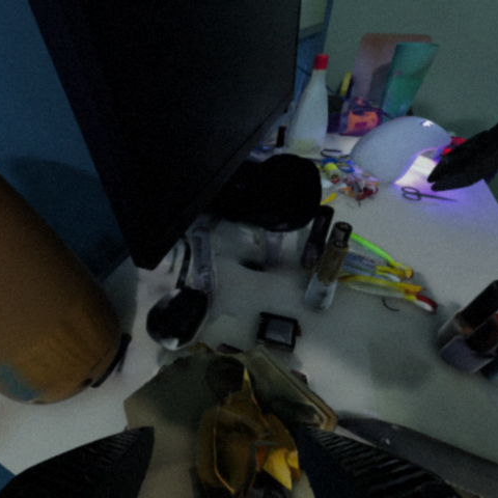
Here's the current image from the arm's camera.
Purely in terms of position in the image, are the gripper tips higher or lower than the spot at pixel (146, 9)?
In the image, the gripper tips appear lower than the spot at pixel (146, 9).

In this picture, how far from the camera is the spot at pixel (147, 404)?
That's 16.7 centimetres.

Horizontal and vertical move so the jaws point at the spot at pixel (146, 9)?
Shift 5.0 centimetres to the left and 24.3 centimetres up.

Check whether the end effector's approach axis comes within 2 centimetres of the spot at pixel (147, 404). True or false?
False.

